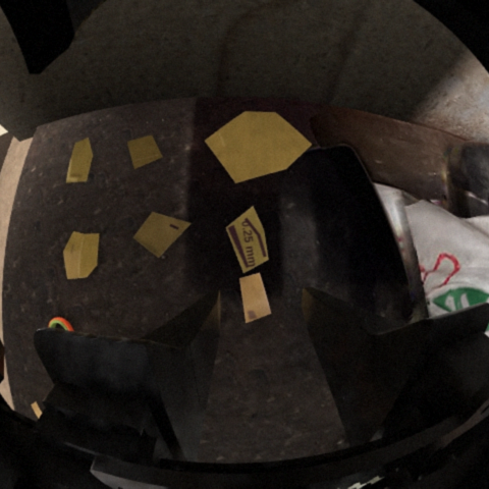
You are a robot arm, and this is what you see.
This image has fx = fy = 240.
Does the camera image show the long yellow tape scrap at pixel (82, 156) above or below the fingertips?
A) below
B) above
B) above
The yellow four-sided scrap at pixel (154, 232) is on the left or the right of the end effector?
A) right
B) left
B) left
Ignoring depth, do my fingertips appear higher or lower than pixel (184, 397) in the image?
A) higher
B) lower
A) higher
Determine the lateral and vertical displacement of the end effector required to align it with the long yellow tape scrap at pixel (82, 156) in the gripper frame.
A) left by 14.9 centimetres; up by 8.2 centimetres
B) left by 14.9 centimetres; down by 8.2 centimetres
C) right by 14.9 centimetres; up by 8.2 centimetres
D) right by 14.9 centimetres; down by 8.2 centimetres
A) left by 14.9 centimetres; up by 8.2 centimetres
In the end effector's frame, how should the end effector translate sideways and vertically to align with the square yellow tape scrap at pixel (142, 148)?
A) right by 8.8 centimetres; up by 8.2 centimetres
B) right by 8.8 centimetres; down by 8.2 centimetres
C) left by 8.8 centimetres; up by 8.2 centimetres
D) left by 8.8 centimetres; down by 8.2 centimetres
C) left by 8.8 centimetres; up by 8.2 centimetres
